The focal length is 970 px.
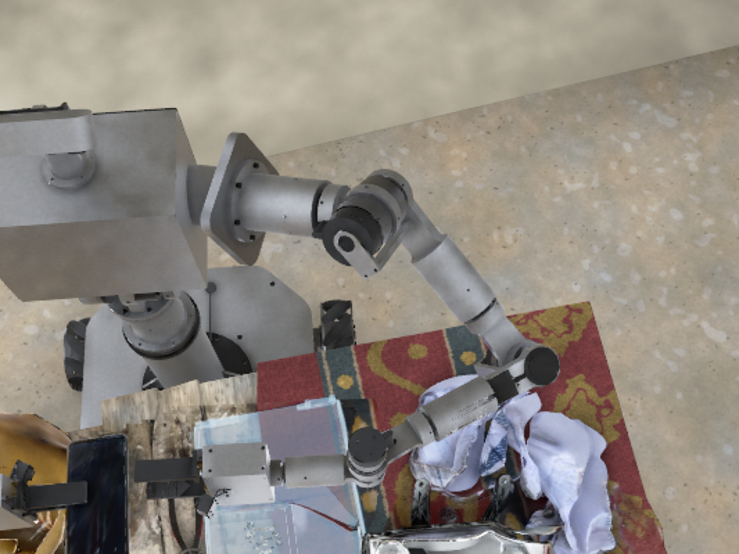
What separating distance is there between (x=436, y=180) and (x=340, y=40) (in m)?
0.57

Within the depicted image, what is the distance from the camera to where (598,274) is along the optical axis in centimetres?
262.1

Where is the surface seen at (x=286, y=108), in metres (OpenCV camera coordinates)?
(-0.245, -0.496, 2.867)

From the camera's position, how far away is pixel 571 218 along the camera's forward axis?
2.69m

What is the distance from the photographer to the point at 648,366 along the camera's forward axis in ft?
8.24

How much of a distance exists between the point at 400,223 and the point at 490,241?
1386mm

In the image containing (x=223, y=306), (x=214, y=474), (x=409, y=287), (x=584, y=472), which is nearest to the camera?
(x=214, y=474)

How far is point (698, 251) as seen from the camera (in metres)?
2.64

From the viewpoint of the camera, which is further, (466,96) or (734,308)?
(466,96)

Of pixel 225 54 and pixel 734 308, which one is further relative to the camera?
pixel 225 54

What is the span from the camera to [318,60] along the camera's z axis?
2.94 metres

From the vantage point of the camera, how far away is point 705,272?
8.586 ft

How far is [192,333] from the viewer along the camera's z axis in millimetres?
1811

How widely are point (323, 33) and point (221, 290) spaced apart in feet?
3.49

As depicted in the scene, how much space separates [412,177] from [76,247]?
1.53 meters

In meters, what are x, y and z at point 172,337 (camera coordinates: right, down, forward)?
(-0.361, 0.111, 1.787)

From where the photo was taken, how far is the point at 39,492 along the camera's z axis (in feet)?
4.30

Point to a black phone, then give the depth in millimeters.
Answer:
(107, 472), 1335 millimeters
